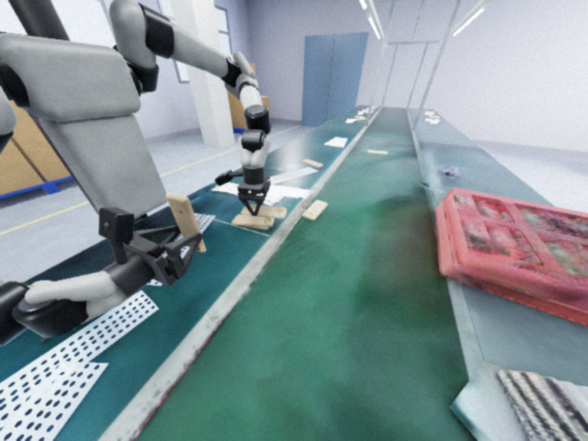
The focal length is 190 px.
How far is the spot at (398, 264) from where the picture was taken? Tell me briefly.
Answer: Maybe 54.3 centimetres.
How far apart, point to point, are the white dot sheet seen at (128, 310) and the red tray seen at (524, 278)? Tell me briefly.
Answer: Best guess: 83.9 centimetres.
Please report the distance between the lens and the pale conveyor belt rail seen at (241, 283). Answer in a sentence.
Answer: I'd estimate 47.5 centimetres.
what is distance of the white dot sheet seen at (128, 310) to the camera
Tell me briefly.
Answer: About 41.1 centimetres.
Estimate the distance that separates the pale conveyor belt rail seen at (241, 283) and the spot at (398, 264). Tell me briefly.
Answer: Close to 42.8 centimetres.
